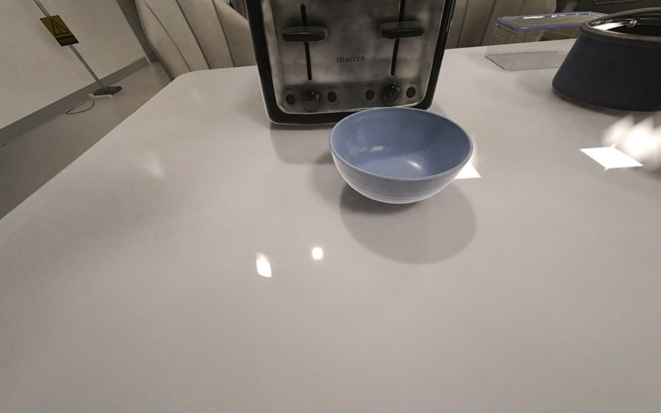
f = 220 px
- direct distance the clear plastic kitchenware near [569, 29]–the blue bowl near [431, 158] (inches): 18
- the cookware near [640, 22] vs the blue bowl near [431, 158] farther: cookware
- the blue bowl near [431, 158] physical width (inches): 5
